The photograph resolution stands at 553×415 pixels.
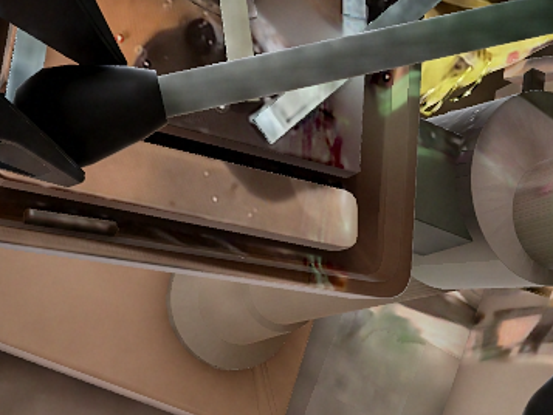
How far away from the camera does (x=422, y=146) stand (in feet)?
2.86

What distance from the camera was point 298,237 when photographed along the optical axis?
2.401 feet

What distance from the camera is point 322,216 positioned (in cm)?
74.3

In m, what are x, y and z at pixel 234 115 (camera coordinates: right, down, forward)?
(-0.028, -0.062, 0.727)

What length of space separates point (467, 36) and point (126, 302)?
1165 millimetres

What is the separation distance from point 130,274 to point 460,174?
681 mm

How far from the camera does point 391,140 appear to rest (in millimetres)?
796

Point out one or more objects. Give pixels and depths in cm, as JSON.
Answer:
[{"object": "long silver strip", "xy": [398, 13], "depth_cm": 80.0}]

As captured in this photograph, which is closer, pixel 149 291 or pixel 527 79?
pixel 527 79

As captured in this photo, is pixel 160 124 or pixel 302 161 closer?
pixel 160 124

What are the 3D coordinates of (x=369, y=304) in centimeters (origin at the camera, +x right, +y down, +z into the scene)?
(9.9, 10.3, 114.7)

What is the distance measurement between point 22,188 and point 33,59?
8.0 cm

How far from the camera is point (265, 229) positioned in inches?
28.41

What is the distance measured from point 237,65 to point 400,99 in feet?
1.63

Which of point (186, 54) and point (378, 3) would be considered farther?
point (378, 3)

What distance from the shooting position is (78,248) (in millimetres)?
663

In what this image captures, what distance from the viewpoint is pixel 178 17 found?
2.370 ft

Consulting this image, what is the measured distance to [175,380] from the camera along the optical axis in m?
1.45
